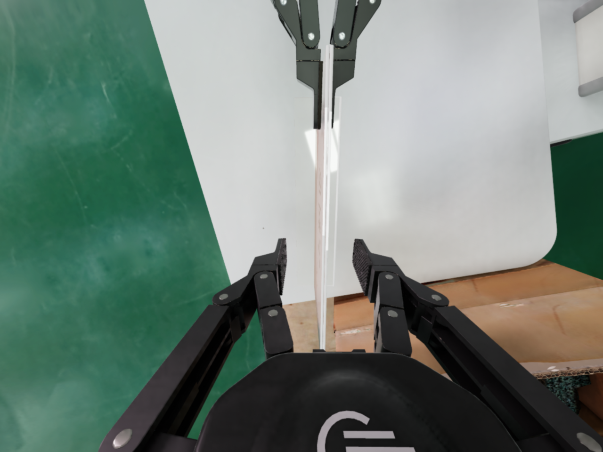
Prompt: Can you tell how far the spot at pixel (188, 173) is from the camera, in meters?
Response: Approx. 1.211 m

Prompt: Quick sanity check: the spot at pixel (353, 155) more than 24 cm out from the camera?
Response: Yes

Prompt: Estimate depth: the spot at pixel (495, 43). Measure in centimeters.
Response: Approx. 34.4 cm

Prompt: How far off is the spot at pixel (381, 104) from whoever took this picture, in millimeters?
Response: Approx. 380 mm

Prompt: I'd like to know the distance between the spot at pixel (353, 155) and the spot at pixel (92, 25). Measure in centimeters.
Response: Approx. 161.9 cm

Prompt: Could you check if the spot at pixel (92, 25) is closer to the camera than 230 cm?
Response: Yes

